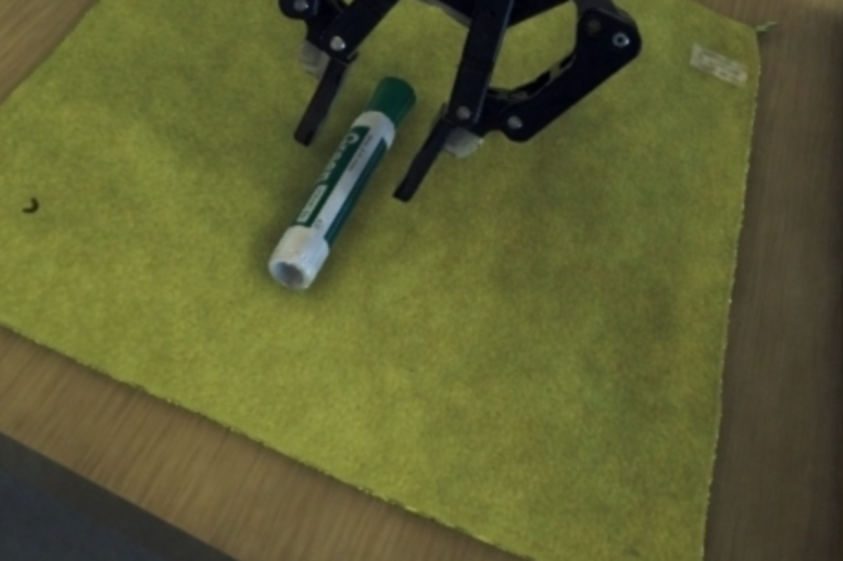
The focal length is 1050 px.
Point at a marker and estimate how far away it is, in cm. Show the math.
Pixel: (358, 165)
Endpoints: (313, 187), (351, 210)
Apparent size = sqrt((351 - 313)^2 + (210 - 187)^2) = 44 px
True size ≈ 1.7 cm
Depth = focal length * true size / apparent size = 1050 * 1.7 / 44 = 40.6 cm
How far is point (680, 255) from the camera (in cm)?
48.8
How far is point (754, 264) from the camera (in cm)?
50.8
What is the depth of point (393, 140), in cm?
46.5
